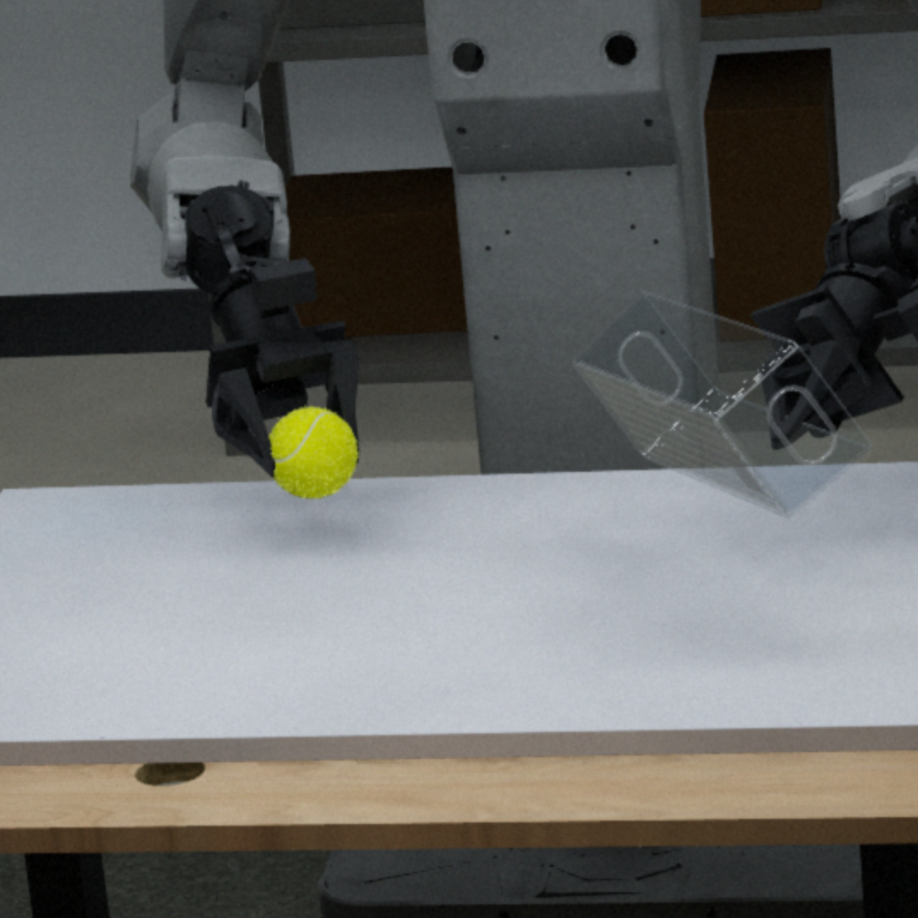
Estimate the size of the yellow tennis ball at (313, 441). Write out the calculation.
True size ≈ 6.5 cm
Edges: (310, 406), (318, 497)
Apparent size = √((318 − 310)² + (497 − 406)²) = 91 px
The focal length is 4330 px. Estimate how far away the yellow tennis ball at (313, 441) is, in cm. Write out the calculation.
Distance from the camera = focal length × true size / apparent size = 4330 × 6.5 / 91 = 309.3 cm
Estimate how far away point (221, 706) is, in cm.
290.9
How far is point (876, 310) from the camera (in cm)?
302.7
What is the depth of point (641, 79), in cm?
336.1
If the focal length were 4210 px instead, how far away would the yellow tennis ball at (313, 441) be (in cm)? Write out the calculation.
Distance from the camera = focal length × true size / apparent size = 4210 × 6.5 / 91 = 300.7 cm
